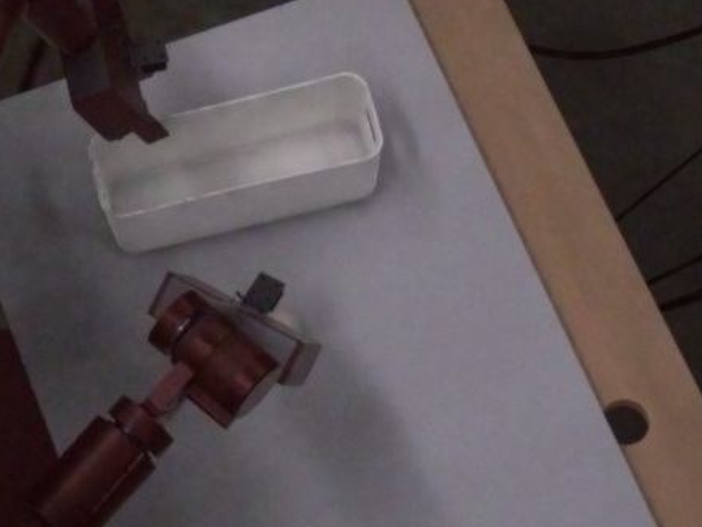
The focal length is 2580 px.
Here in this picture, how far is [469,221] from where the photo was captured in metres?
2.56

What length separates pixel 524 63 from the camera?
8.732ft

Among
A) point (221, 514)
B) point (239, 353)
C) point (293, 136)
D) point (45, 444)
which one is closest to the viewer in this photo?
point (239, 353)

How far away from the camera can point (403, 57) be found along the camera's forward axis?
8.673 feet

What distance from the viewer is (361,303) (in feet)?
8.29

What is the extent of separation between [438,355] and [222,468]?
0.774 feet

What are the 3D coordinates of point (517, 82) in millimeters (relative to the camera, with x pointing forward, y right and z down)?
(2652, 172, -186)

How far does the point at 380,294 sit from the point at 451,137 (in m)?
0.19

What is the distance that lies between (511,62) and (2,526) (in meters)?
0.76

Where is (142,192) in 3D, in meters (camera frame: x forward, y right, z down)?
(2.579, -0.208, -0.071)

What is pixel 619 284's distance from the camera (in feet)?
8.37

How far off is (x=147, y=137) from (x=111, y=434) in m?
0.43

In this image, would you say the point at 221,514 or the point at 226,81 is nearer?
the point at 221,514

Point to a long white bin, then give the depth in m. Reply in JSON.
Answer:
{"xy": [156, 203], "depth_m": 2.573}

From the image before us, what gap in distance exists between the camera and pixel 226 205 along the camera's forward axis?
250.3 cm

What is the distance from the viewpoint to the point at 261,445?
246.3 centimetres

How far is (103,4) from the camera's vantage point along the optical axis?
7.838 feet

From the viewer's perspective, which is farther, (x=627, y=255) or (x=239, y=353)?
(x=627, y=255)
